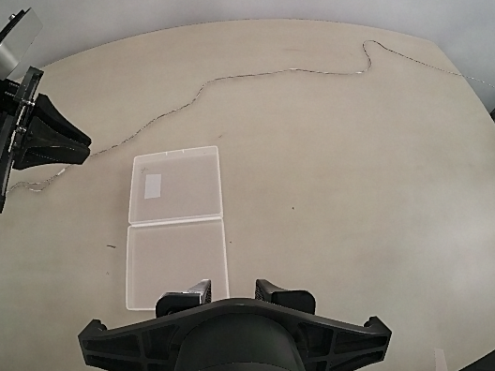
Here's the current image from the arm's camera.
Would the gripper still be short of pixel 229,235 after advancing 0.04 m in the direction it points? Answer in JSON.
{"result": true}
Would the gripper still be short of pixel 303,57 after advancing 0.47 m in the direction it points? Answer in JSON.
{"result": false}
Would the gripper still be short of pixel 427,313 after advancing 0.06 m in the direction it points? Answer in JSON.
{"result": false}
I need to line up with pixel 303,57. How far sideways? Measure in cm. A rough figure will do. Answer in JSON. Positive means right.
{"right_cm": 13}
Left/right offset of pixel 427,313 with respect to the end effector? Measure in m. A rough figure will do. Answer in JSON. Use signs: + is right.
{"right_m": 0.23}
